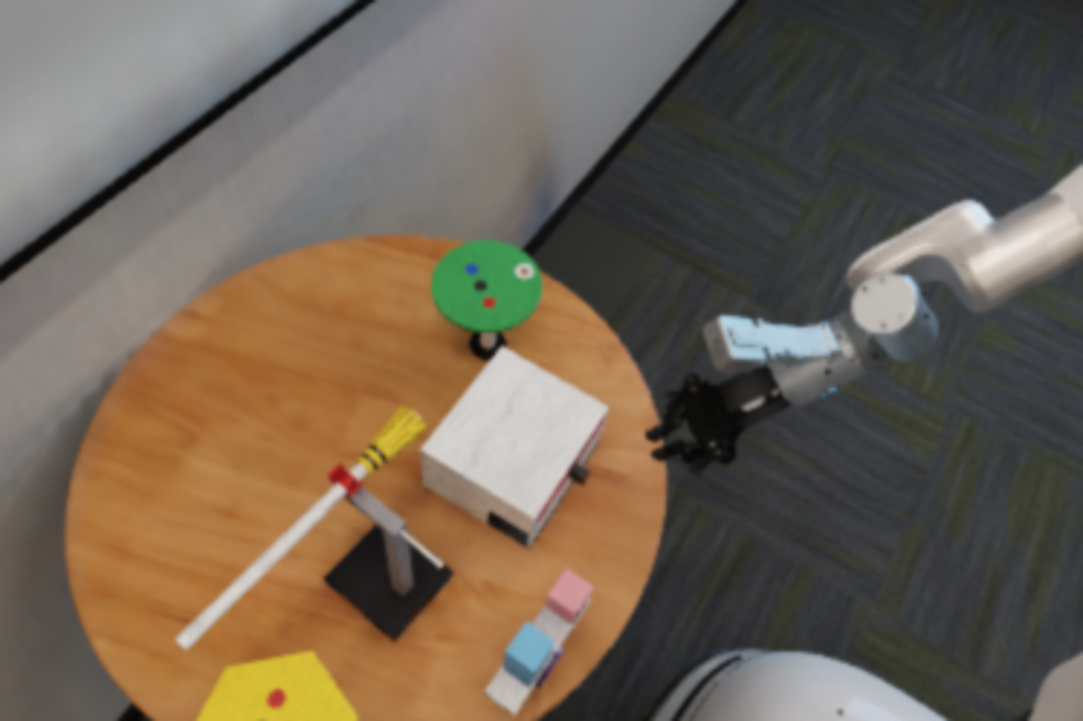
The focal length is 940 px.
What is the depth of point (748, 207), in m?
2.32
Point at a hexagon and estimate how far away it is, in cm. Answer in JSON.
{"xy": [282, 696], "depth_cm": 73.2}
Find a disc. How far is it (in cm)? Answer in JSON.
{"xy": [482, 293], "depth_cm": 101.8}
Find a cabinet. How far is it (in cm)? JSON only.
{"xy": [490, 427], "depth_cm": 93.0}
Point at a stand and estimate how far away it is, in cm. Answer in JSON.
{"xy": [401, 574], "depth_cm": 84.3}
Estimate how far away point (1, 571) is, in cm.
101.1
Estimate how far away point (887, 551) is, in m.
1.84
